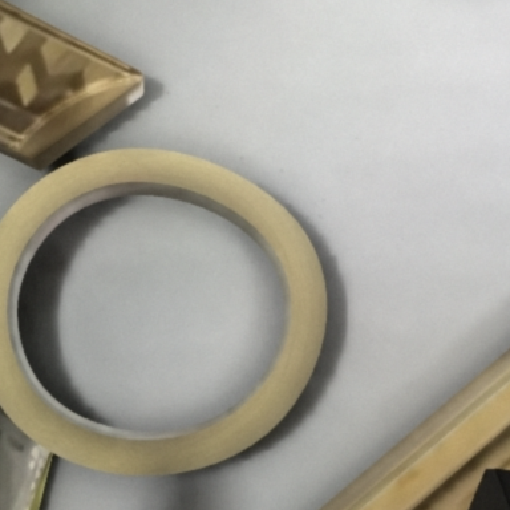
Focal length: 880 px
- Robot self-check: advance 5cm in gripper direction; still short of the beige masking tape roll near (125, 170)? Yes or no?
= yes
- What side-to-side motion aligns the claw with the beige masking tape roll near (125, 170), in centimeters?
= right by 0.3
